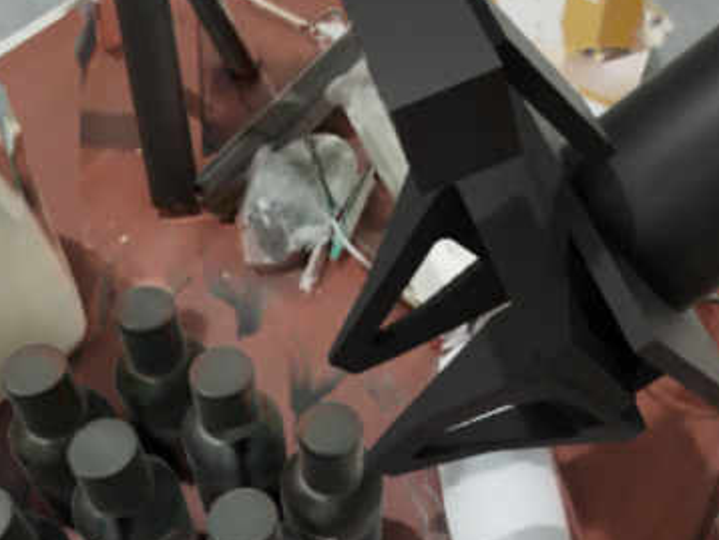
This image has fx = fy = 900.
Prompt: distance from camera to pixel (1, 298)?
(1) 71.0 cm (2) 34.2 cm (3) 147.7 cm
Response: (2) 34.2 cm

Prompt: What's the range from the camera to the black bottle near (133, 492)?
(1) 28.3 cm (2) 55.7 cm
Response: (1) 28.3 cm

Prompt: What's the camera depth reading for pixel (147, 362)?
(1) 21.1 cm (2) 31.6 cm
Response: (2) 31.6 cm

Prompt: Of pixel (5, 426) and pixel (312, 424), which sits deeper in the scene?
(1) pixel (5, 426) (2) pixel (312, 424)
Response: (1) pixel (5, 426)

